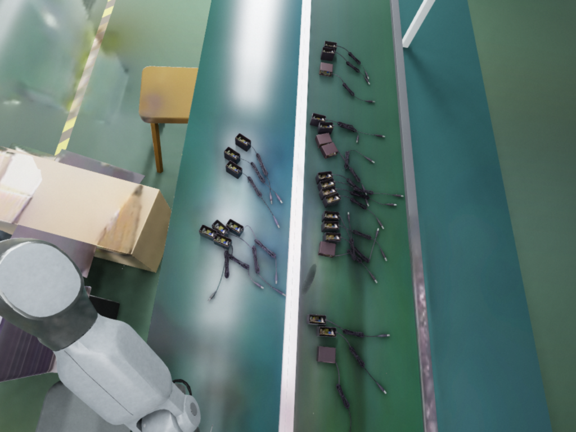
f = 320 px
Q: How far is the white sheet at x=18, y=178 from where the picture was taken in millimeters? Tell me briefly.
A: About 1301 mm.
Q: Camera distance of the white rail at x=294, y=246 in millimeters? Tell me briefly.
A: 1008 mm, roughly.
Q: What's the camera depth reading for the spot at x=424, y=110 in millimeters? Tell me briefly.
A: 1287 mm, roughly.
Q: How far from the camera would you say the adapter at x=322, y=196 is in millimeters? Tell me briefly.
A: That's 1064 mm.
